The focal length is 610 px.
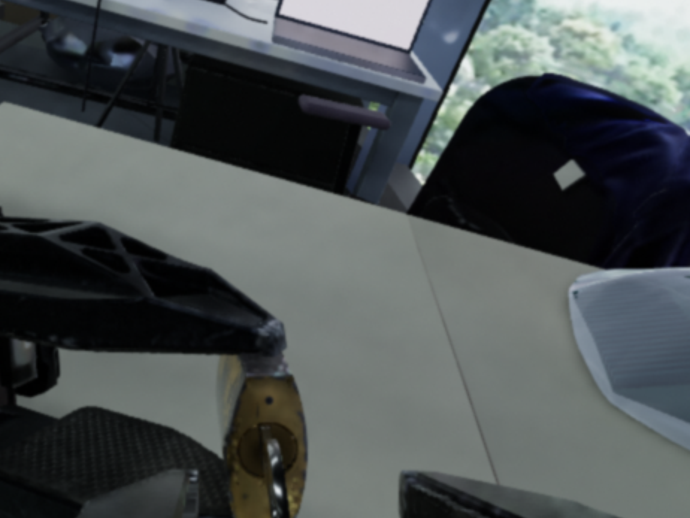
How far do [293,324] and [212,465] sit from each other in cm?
29.2

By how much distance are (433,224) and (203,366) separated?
0.329 meters

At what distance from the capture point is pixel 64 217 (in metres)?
0.399

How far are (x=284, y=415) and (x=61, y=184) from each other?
0.415 meters

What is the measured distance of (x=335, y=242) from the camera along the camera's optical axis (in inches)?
20.09

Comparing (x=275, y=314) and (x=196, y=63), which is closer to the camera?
(x=275, y=314)

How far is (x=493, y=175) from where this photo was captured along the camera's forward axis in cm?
129.7

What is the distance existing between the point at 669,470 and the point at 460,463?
0.143 metres

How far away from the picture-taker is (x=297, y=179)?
1479 millimetres

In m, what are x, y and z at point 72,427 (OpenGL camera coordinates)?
(-0.054, -0.033, -0.114)

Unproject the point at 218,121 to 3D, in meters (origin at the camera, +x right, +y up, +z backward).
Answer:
(-0.303, 0.324, -1.379)

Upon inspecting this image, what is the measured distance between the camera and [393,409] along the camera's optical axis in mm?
368

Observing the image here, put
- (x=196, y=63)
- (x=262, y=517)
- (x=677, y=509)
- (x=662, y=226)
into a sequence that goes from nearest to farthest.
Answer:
(x=262, y=517), (x=677, y=509), (x=662, y=226), (x=196, y=63)

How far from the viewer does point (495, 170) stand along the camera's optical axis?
1.294 metres

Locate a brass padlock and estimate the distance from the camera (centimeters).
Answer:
(253,406), 8.2 centimeters

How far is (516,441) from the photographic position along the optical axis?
0.388 meters

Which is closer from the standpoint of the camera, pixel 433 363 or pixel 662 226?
pixel 433 363

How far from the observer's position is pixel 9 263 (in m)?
0.095
